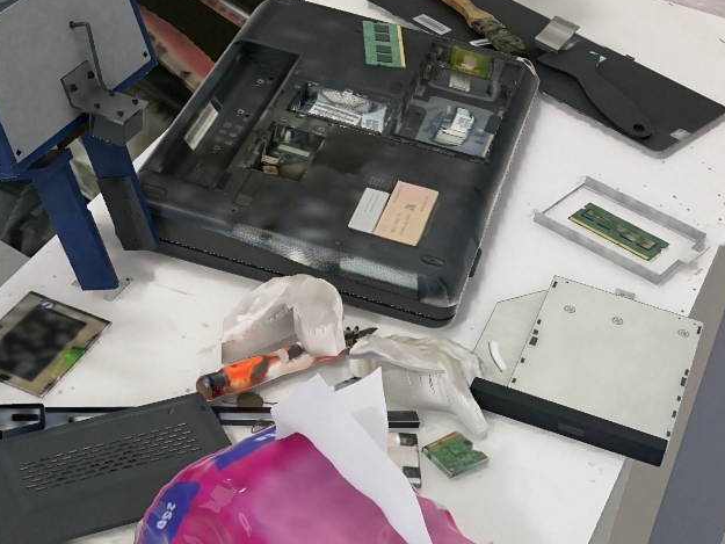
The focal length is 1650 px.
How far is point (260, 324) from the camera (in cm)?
96.8
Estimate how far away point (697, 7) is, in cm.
165.1
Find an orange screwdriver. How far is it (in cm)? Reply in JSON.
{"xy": [269, 365], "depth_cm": 95.7}
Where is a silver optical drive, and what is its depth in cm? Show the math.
Pixel: (622, 370)
Edge pixels: (485, 327), (684, 392)
Apparent size = √((684 - 485)² + (392 - 327)²) = 209 px
Actual size ≈ 12.6 cm
Distance from the camera = focal length × actual size / apparent size = 1650 × 12.6 / 209 = 99.5 cm
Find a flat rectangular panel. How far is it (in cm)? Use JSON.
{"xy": [28, 334], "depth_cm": 97.6}
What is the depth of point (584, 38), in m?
1.352
